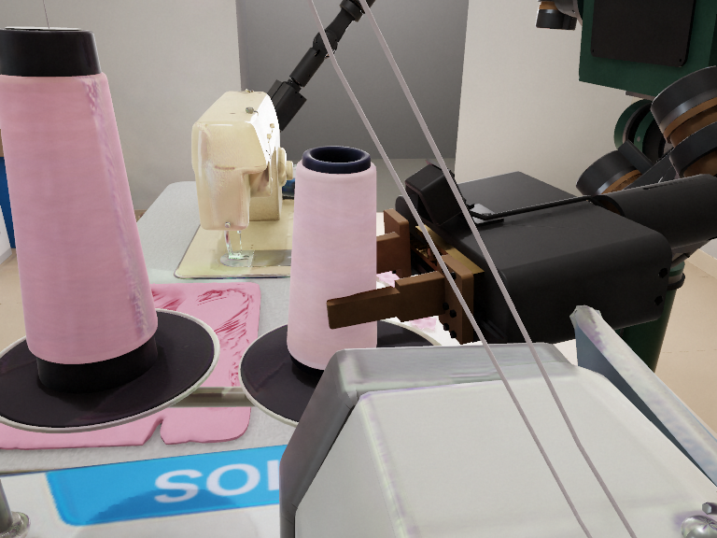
Out of the surface at (547, 319) and the cream sewing machine near (231, 200), the one further from the camera is the cream sewing machine near (231, 200).
Out of the surface at (526, 376) and the surface at (81, 280), the one further from the camera is the surface at (81, 280).
Out of the surface at (93, 198) and the surface at (630, 427), the one further from the camera is the surface at (93, 198).
Out of the pink thread cone near (43, 131) and the surface at (222, 375), the one further from the camera is the surface at (222, 375).
The direct distance between the surface at (93, 198) and the pink thread cone near (43, 131) works out to 3.5 cm.
The surface at (609, 435) lies at roughly 17.3 cm from the camera.
